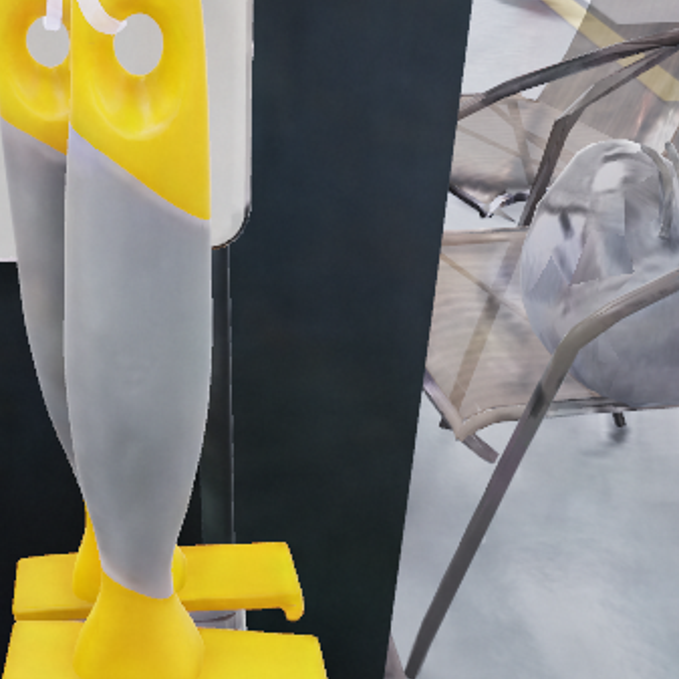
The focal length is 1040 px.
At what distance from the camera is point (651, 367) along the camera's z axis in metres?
1.209

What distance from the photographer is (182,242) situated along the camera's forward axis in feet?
0.492

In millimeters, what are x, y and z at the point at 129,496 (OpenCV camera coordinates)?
(-36, 27, 175)

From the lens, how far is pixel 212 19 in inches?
9.20

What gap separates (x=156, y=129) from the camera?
141mm

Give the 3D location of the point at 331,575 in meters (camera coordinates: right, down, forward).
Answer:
(-0.004, 0.091, 0.406)

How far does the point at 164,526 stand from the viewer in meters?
0.181

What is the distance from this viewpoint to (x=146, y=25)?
0.758 feet

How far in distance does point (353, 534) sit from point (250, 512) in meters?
0.040

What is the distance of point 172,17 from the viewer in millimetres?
135

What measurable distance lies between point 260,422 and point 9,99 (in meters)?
0.210

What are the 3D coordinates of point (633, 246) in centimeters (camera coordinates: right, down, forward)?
(32.7, -10.4, 121.0)

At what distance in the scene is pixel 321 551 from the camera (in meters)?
0.398

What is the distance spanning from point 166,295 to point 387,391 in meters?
0.208

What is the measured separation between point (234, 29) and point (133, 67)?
0.98 inches

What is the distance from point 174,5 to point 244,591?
0.137 meters

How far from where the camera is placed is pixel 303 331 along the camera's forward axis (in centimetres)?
34.0
